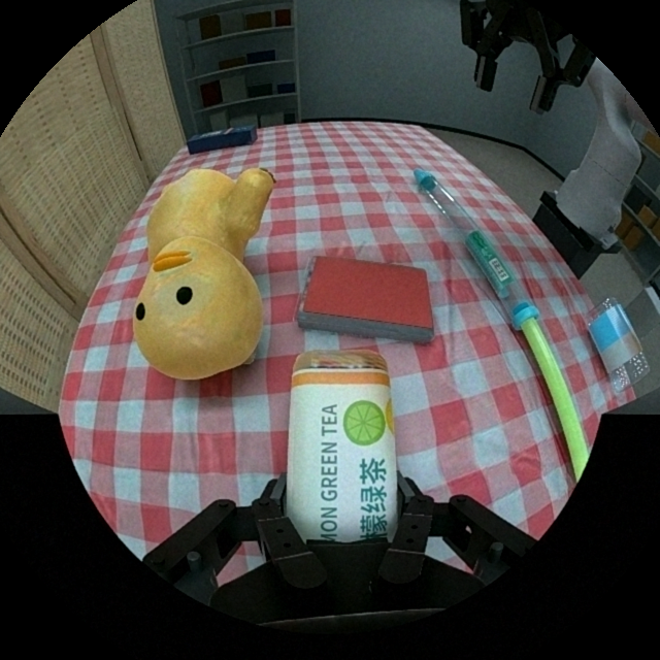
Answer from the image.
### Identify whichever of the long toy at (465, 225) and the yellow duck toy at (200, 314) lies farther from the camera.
the long toy

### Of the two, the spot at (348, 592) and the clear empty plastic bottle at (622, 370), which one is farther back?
the clear empty plastic bottle at (622, 370)

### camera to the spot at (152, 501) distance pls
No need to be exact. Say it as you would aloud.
fifteen centimetres

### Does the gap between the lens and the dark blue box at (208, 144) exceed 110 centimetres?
no

